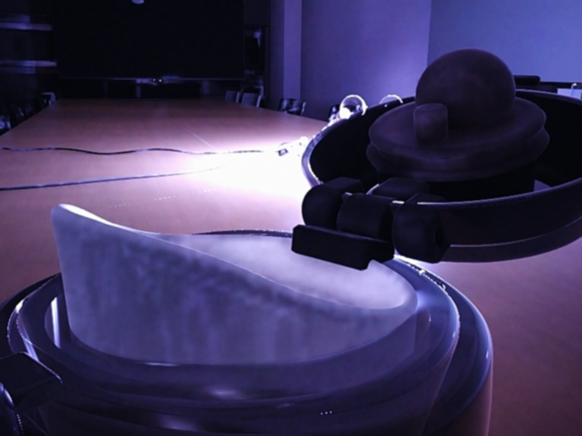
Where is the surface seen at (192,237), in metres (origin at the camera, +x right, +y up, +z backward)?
(-0.016, -0.003, -0.090)

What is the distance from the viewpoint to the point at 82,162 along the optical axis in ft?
4.81

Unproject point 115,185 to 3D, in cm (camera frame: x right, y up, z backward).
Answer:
(-37.4, 7.0, -117.8)

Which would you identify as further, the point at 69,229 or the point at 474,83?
the point at 474,83

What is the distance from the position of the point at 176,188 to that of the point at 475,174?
3.570 ft

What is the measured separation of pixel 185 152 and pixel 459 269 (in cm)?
111.4

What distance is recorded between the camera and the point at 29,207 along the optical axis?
0.97 m

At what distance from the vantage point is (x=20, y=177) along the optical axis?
1.25m

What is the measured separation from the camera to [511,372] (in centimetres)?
45.3

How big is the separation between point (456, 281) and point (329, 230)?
0.59 m

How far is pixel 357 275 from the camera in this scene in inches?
3.25

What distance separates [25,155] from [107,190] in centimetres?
60.0

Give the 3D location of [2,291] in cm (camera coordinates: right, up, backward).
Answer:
(-31.5, -8.0, -60.4)

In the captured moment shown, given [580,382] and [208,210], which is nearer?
[580,382]

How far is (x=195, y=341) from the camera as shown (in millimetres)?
53

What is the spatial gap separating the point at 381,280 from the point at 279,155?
1.54 metres

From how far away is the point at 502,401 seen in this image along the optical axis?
0.41 meters

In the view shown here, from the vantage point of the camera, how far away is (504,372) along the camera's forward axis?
0.45m

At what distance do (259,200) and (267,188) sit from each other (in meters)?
0.12

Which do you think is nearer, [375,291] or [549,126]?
[375,291]

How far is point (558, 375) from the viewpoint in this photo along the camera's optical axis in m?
0.45

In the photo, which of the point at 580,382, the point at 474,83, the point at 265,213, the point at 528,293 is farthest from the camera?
the point at 265,213

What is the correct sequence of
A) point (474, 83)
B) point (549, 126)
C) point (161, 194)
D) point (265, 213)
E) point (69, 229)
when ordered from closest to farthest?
point (69, 229) < point (474, 83) < point (549, 126) < point (265, 213) < point (161, 194)
